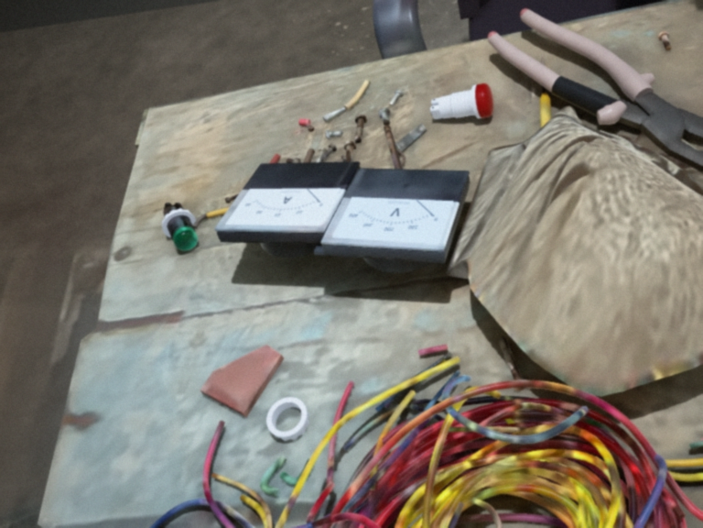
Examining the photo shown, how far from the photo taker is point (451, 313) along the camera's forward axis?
1.761 ft

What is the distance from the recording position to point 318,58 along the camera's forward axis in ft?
6.354

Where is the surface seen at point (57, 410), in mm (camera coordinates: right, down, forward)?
(-578, 287, 1522)

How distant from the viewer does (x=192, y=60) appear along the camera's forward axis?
6.838ft

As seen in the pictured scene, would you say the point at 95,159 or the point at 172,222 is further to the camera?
the point at 95,159

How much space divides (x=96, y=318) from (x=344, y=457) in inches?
49.48

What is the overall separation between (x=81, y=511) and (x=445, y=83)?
443mm

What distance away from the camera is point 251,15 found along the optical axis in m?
2.132

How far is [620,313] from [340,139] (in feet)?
1.009

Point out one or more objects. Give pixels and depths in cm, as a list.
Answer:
- red capped indicator lamp (475, 102): 61.8 cm
- pink handled pliers (667, 135): 55.6 cm
- voltmeter (413, 221): 52.7 cm
- ammeter (267, 218): 55.7 cm

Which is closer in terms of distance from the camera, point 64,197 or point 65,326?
point 65,326

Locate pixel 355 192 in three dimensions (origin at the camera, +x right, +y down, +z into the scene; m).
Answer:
(0.003, -0.052, 0.565)

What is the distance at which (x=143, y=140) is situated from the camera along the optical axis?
2.452ft

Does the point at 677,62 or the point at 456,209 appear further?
the point at 677,62

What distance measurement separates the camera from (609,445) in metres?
0.424

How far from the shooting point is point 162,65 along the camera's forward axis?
2112 mm

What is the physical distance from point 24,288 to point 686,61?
60.43 inches

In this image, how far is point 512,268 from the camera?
19.27 inches
